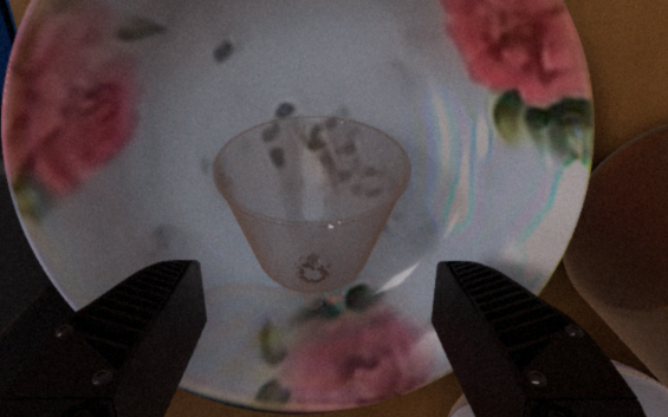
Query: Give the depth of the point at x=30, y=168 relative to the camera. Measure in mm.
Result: Around 158 mm.
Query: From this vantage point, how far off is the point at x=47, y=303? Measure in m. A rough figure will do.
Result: Estimated at 0.48 m.
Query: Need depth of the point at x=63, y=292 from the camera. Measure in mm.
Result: That's 173 mm.
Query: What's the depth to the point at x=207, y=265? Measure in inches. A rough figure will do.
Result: It's roughly 8 in from the lens.
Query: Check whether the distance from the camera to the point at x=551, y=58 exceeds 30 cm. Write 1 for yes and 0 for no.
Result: 0
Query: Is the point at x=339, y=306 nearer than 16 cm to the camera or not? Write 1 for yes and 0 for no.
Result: 0
